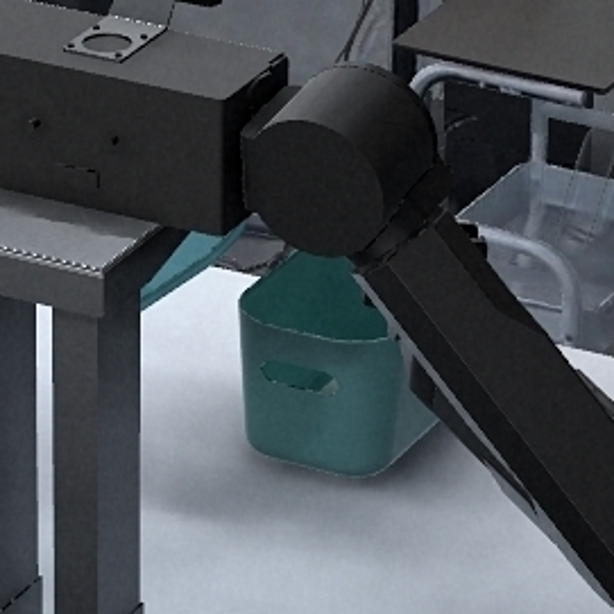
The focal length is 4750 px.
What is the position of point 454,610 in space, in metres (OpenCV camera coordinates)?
(0.129, 0.266, 4.158)

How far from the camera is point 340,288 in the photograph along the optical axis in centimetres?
455.3

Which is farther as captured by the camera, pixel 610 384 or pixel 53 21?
pixel 610 384

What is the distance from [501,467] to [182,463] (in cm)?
67.8

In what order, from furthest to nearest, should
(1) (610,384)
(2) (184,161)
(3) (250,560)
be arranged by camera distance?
(1) (610,384) > (3) (250,560) > (2) (184,161)

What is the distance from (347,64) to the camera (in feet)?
12.108

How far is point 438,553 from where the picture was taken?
13.946 feet

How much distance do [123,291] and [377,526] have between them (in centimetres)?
69.7

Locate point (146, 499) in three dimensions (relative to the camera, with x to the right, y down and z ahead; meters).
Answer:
(-0.147, 0.176, 4.334)

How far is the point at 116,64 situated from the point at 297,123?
16.6 cm

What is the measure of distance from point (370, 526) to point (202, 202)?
2.266 ft

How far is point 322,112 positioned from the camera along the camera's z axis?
362.6 cm

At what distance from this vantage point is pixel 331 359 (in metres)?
4.311

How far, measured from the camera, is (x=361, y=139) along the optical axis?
3615 millimetres

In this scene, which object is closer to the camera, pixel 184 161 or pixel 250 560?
pixel 184 161

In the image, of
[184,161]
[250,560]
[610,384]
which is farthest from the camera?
[610,384]

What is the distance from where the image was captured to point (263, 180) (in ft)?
12.019

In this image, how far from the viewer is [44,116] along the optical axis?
12.186ft

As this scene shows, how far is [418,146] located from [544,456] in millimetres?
259

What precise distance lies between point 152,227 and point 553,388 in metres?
0.336

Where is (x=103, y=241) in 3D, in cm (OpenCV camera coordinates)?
(-15.8, -5.1, 367.4)

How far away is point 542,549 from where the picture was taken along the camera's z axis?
4.262 meters
